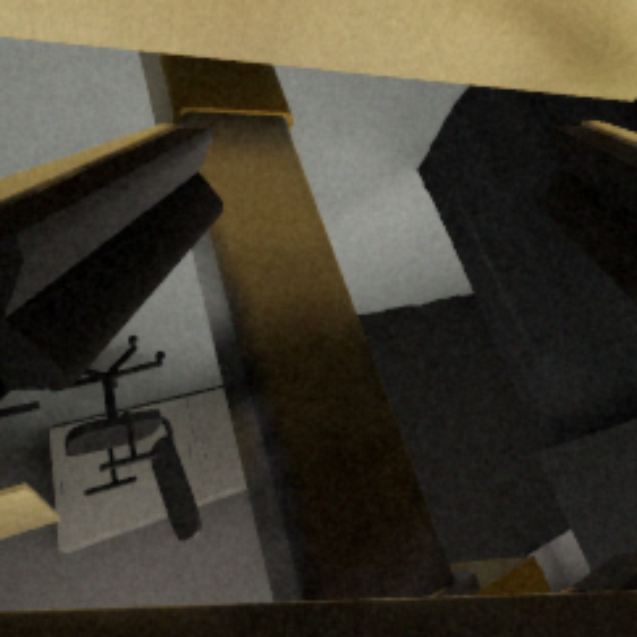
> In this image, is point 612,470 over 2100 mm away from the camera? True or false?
False
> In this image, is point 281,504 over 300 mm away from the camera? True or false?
True
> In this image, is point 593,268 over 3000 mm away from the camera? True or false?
False
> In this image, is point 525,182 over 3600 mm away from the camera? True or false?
False
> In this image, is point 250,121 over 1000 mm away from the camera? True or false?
False
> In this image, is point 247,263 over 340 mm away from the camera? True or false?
True
